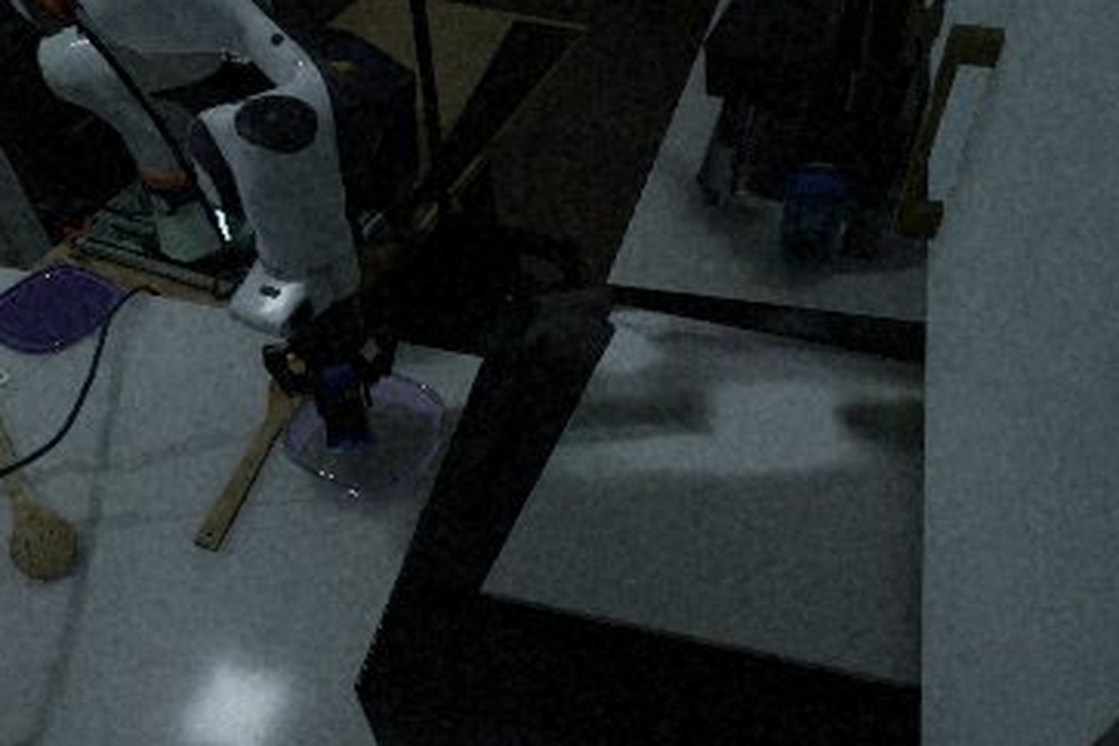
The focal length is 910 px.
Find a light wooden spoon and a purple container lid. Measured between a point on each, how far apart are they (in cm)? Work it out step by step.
Light wooden spoon: at (44, 519), depth ≈ 99.2 cm
Purple container lid: at (26, 328), depth ≈ 122.0 cm
Offset across the image ≈ 27.3 cm
Depth offset = 122.0 − 99.2 = 22.8 cm
Straight-line distance = √(offset across the image² + depth offset²) = √(27.3² + 22.8²) = 35.6 cm
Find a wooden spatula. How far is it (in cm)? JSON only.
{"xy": [241, 485], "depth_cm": 101.5}
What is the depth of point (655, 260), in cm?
127.6
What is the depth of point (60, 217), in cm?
162.0
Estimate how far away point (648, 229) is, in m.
1.326
